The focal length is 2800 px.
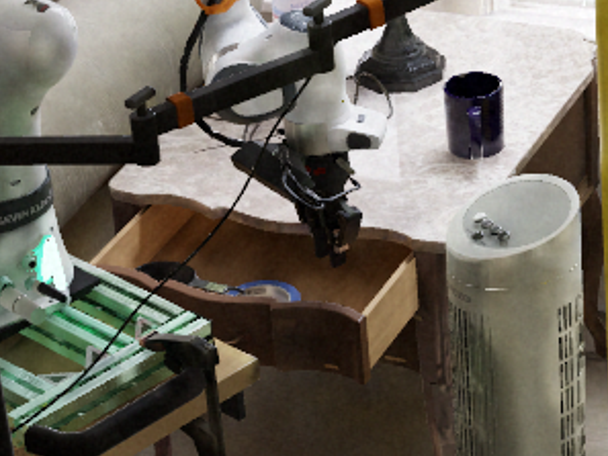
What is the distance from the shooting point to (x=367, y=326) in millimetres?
3639

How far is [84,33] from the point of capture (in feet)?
13.160

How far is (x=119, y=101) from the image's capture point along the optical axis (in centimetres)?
397.5

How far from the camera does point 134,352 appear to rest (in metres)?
3.184

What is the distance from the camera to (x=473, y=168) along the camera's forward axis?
153.03 inches

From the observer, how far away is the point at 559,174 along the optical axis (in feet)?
13.592

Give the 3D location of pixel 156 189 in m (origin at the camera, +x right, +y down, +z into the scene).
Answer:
(-0.206, -0.055, 3.911)

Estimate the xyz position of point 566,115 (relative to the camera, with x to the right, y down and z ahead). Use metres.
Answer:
(0.382, -0.164, 4.127)

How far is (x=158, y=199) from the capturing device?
3.904 meters

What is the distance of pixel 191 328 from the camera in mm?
3214

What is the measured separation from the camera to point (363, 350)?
363.1 cm
